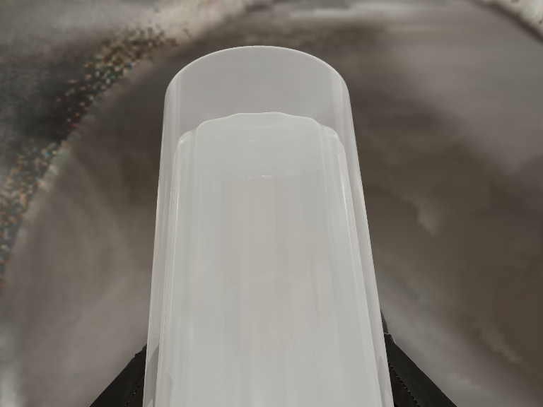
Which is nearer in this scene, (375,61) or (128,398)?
(128,398)

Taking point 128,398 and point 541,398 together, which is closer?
point 128,398

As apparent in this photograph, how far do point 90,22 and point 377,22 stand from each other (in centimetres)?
12.0

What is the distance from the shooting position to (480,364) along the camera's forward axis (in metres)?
0.119

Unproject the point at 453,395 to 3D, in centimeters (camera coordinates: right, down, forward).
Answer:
(6.7, 7.1, 11.8)

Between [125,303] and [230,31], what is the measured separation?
0.387 ft

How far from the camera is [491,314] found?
0.400 feet

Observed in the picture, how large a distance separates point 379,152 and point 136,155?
99 mm

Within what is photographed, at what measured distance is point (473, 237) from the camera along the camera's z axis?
126 mm

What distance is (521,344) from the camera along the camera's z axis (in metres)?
0.120

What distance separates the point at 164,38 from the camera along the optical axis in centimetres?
13.4

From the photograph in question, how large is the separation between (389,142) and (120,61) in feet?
0.385

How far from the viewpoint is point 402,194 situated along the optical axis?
5.04 inches

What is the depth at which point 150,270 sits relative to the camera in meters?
0.124

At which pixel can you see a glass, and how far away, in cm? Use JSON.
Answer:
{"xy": [269, 332], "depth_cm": 5.9}

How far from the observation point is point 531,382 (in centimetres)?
11.8

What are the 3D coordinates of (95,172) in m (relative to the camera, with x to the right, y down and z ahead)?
(-0.071, -0.012, 0.128)
